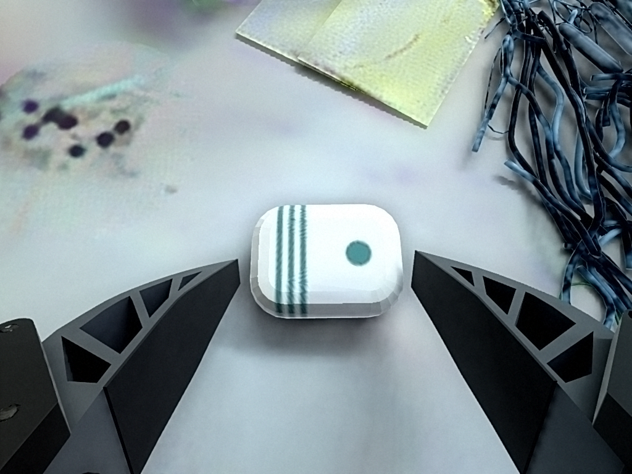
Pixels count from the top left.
Q1. Let me check the distance from the surface at x=365, y=34 to the white earphone case seen at x=338, y=261. Reply in plain English.
A1. I get 13.3 cm.

Q2. Let me check the distance from the surface at x=201, y=347 to the surface at x=429, y=310. Reply in plain English.
A2. I get 7.5 cm.

Q3. Let me check the distance from the surface at x=276, y=232 to the surface at x=120, y=370. Reply in plain English.
A3. I get 7.5 cm.

Q4. Let me check the distance from the surface at x=187, y=274 to the surface at x=466, y=380. Reply in plain English.
A4. I get 8.7 cm.

